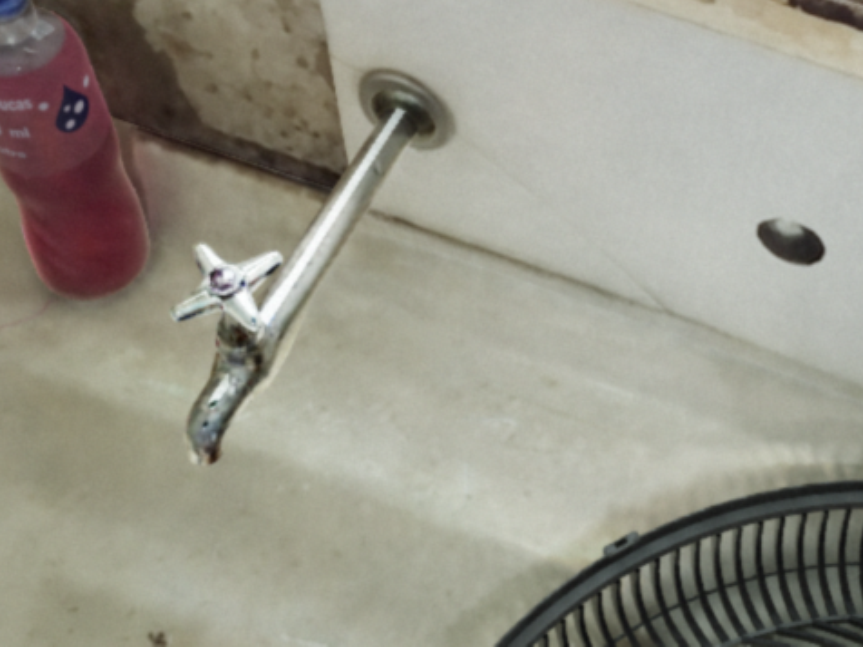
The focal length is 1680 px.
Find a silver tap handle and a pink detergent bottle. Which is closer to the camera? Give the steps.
Silver tap handle: at (229, 289), depth ≈ 68.9 cm
Pink detergent bottle: at (11, 98), depth ≈ 83.3 cm
Comparison: 68.9 < 83.3
Answer: silver tap handle
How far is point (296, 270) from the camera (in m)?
0.757
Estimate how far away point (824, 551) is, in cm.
86.1
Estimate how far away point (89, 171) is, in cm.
89.1
